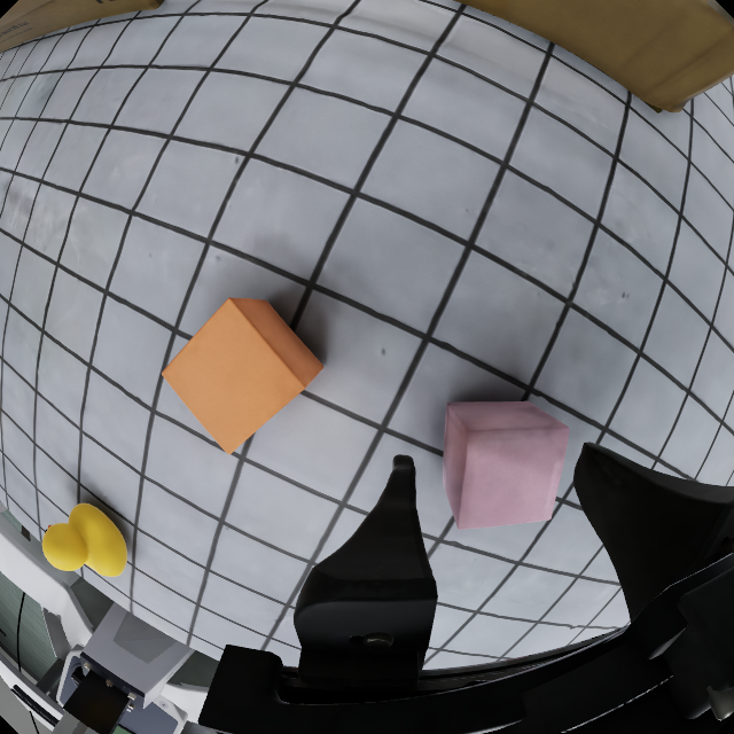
the orange cube block at pixel [220, 382] further than 5 cm from cam
Yes or no?
=> yes
How far into the scene is the pink block at pixel [482, 452], counting from the camera in cm? Round it.
=> 10 cm
Find the real distance, not the image one, between the yellow rubber duck at pixel [61, 545] and the pink block at pixel [482, 452]. Use cm. Round it.
=> 21 cm
